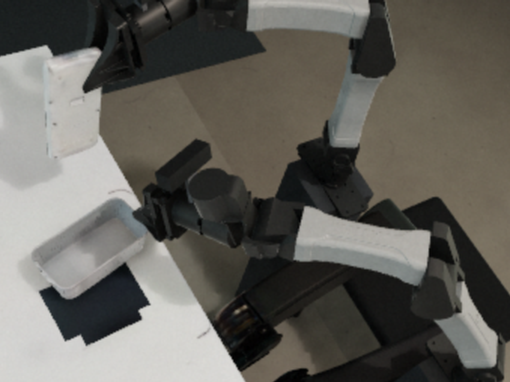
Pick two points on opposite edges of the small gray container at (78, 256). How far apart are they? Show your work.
Real size ≈ 10.2 cm
Edges: (74, 222), (109, 273)
Size in the image = √((109 − 74)² + (273 − 222)²) = 62 px
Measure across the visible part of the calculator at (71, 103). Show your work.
Real size ≈ 8.8 cm
Edges: (43, 104), (100, 102)
Size in the image = √((100 − 43)² + (104 − 102)²) = 57 px
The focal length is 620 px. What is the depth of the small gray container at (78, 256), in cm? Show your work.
Distance from the camera = focal length × real size ÷ size in the image = 620 × 10.2 ÷ 62 = 102.0 cm
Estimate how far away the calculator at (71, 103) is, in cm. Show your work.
Distance from the camera = focal length × real size ÷ size in the image = 620 × 8.8 ÷ 57 = 95.7 cm
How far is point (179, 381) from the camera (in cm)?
102.2
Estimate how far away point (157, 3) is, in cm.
88.9
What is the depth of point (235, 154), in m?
2.19
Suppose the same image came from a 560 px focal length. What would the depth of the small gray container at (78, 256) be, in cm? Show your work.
Distance from the camera = focal length × real size ÷ size in the image = 560 × 10.2 ÷ 62 = 92.1 cm
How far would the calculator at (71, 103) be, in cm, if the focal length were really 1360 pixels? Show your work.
Distance from the camera = focal length × real size ÷ size in the image = 1360 × 8.8 ÷ 57 = 210.0 cm
